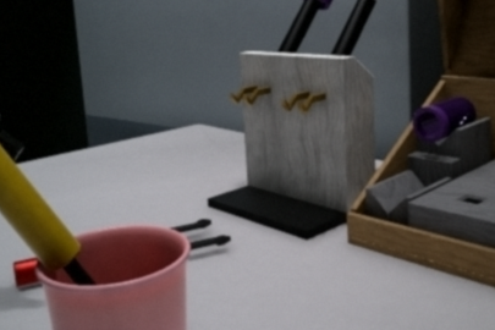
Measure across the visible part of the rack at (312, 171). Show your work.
Real size: about 14.8 cm
Edge pixels: (281, 231), (318, 55)
Size in the image = sqrt((318 - 281)^2 + (231 - 55)^2) = 180 px
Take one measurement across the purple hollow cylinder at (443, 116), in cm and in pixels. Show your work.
Real size: about 2.7 cm
Edge pixels: (439, 102), (449, 134)
Size in the image = sqrt((449 - 439)^2 + (134 - 102)^2) = 34 px
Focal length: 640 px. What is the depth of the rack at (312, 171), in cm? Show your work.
Depth = focal length * real size / size in the image = 640 * 14.8 / 180 = 52.6 cm
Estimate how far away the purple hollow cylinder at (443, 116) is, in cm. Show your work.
Depth = focal length * real size / size in the image = 640 * 2.7 / 34 = 50.8 cm
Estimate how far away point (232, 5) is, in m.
1.029
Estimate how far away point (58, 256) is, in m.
0.277
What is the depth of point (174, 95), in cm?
115.7
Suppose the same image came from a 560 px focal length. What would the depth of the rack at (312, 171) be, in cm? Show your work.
Depth = focal length * real size / size in the image = 560 * 14.8 / 180 = 46.0 cm
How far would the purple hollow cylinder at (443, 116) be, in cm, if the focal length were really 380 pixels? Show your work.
Depth = focal length * real size / size in the image = 380 * 2.7 / 34 = 30.2 cm
